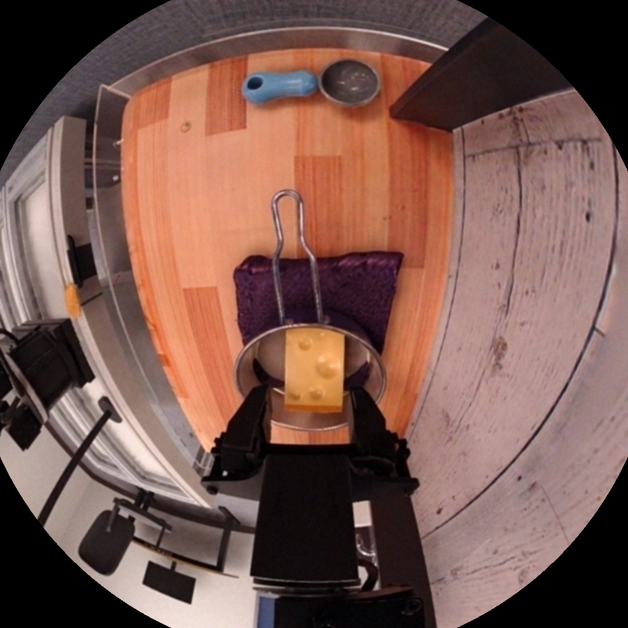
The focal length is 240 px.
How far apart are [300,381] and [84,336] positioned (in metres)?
0.273

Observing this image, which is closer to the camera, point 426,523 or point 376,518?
point 426,523

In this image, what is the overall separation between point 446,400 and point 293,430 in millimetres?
155

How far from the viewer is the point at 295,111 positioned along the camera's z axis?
11.3 centimetres

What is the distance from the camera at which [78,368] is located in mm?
192

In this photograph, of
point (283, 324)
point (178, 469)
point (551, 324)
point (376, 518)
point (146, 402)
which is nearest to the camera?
point (551, 324)

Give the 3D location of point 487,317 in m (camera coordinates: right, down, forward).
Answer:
(0.100, 0.002, 0.112)

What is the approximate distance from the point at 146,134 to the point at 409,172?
0.196 metres

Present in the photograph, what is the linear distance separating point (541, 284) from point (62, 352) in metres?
0.410

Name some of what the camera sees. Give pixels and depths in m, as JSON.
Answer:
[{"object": "silver metal vessel", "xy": [271, 330], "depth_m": 0.126}]

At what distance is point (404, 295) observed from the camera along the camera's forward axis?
0.544 ft

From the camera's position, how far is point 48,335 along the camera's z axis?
0.153m

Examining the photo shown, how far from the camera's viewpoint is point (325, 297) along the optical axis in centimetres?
14.8

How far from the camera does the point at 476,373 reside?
0.394 ft

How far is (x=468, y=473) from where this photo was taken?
0.356 ft

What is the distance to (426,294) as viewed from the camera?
165 mm

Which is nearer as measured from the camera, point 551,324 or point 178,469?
point 551,324

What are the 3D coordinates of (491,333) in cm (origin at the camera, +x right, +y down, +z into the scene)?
(10.0, 1.1, 10.8)
